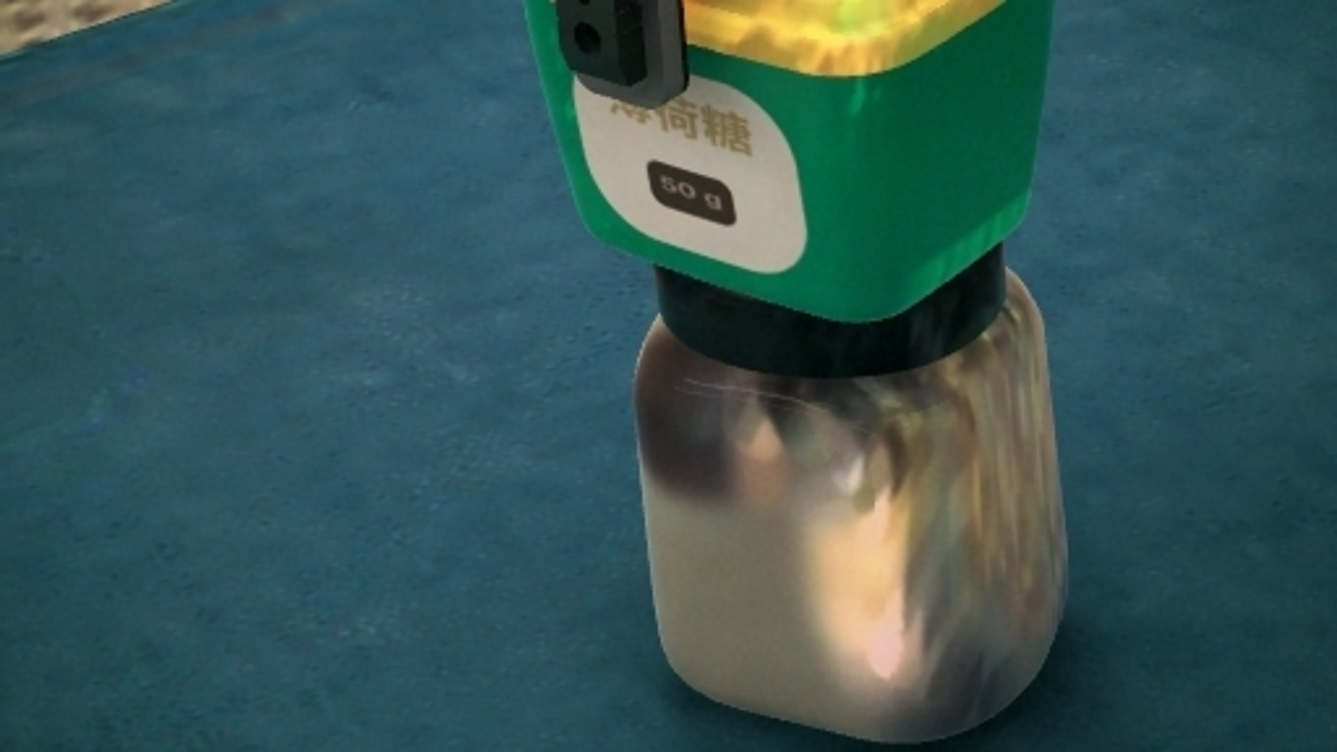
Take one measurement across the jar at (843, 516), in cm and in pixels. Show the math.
Physical size ≈ 8.3 cm
Opposite edges: (648, 538), (1062, 493)
Size in pixels = √((1062 − 648)² + (538 − 493)²) = 416 px
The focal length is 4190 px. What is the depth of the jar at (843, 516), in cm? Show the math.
Depth = focal length × physical size ÷ size in pixels = 4190 × 8.3 ÷ 416 = 83.6 cm
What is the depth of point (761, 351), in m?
0.786
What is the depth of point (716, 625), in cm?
81.9
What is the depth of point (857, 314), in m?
0.766
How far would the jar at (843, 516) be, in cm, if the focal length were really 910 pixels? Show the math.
Depth = focal length × physical size ÷ size in pixels = 910 × 8.3 ÷ 416 = 18.2 cm
